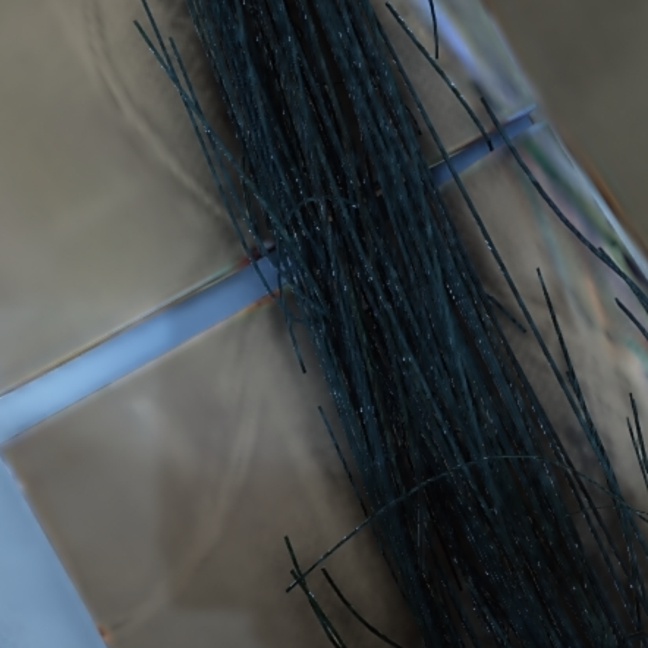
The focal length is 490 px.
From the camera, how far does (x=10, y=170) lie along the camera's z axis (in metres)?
0.127

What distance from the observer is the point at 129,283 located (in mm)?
128

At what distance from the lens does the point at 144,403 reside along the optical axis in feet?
0.414

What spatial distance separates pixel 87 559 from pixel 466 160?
0.490 feet

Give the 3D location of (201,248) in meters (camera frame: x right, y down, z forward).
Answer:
(-0.033, -0.020, 0.129)

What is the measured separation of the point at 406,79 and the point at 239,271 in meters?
0.065

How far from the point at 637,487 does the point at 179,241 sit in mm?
137

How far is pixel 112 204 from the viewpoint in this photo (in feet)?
0.420

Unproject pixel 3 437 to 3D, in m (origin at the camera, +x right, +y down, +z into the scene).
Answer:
(-0.088, 0.031, 0.129)

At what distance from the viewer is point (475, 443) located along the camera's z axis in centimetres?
12.1

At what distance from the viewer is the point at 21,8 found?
129mm

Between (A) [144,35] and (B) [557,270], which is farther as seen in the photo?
(B) [557,270]

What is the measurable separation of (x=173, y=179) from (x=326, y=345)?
6.0 centimetres

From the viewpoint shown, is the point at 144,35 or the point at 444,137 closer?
the point at 144,35

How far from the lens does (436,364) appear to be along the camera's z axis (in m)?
0.122

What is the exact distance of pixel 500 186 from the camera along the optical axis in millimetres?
136

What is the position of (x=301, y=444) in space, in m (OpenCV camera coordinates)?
(-0.006, 0.032, 0.128)

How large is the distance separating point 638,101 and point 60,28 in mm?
143

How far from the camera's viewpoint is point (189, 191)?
0.130m
